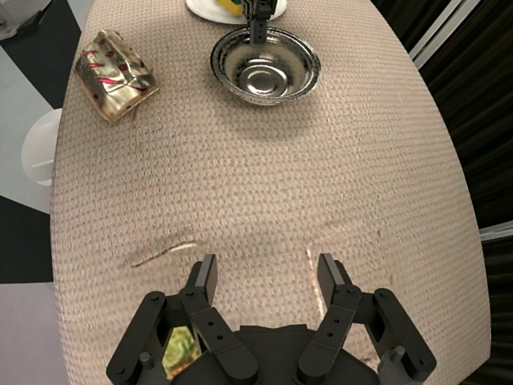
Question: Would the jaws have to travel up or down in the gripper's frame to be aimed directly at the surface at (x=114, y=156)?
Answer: up

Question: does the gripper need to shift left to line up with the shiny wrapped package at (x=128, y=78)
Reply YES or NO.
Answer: YES

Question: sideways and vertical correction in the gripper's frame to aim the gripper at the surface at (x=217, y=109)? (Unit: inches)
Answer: left by 2.2 inches / up by 4.0 inches

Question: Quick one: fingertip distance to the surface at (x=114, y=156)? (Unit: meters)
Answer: 0.219 meters

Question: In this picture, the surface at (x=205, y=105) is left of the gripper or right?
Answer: left

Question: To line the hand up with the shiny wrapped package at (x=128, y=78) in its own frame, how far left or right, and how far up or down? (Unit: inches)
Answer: left by 6.3 inches / up by 5.8 inches

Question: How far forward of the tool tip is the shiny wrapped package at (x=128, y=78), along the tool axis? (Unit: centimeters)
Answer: 14.2 centimeters

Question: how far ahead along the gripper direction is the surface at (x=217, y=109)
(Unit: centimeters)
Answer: 17.1 centimeters

